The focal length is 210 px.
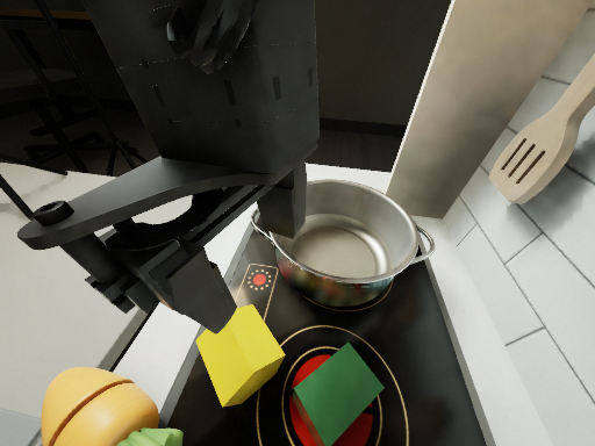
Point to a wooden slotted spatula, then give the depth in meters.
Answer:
[552,142], 0.127 meters

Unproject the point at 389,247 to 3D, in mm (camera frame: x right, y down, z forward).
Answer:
(90, 24, 208)

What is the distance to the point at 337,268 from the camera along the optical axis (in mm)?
204

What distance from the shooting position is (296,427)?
0.12 m

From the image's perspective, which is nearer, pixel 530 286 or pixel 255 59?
pixel 255 59

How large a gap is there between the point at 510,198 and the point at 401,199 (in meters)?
0.11

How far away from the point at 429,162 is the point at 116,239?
0.26 meters

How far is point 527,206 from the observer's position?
0.16 meters

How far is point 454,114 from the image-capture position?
192 millimetres

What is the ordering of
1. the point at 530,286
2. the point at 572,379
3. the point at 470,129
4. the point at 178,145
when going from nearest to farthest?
1. the point at 178,145
2. the point at 572,379
3. the point at 530,286
4. the point at 470,129

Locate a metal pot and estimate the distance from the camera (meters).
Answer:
[345, 263], 0.209 meters

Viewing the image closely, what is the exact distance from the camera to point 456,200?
0.810 feet

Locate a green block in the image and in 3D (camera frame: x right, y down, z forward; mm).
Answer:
(348, 378), at (26, 81, 112)

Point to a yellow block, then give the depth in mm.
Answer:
[239, 372], 114 mm

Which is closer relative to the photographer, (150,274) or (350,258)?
(150,274)

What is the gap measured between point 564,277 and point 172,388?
25.2 centimetres

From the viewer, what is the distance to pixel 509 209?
6.92 inches

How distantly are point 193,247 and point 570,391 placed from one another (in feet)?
0.69

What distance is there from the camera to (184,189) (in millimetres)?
52

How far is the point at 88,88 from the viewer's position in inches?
23.31

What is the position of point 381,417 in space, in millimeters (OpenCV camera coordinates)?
(50, 116, 128)
